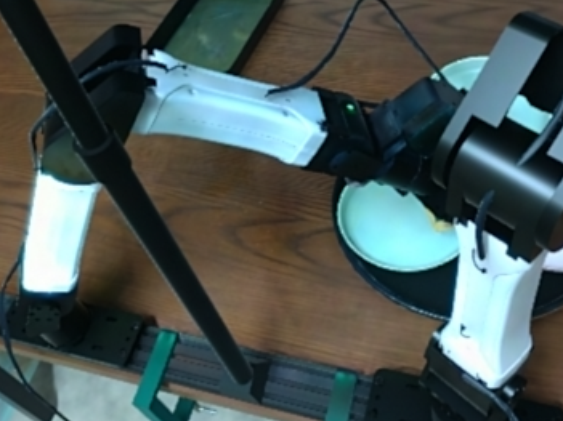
* **the point at column 85, row 298 z-depth:** 94.5 centimetres
* **the point at column 382, row 224 z-depth:** 90.9 centimetres
* **the point at column 31, row 400 z-depth:** 157.6 centimetres
* **the point at column 199, row 146 z-depth:** 107.0 centimetres
* **the point at column 321, row 264 z-depth:** 90.1 centimetres
* **the point at column 162, row 10 z-depth:** 130.0 centimetres
